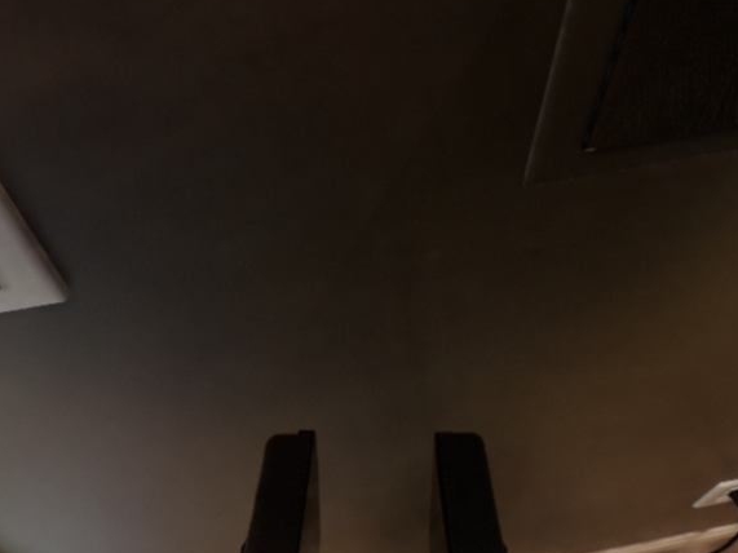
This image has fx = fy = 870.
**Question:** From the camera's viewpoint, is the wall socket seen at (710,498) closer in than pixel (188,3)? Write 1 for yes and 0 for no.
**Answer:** 0

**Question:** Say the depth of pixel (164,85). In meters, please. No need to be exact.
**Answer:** 0.29m

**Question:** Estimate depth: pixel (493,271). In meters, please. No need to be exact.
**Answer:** 0.46m

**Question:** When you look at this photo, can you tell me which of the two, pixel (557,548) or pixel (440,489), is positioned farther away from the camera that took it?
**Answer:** Pixel (557,548)

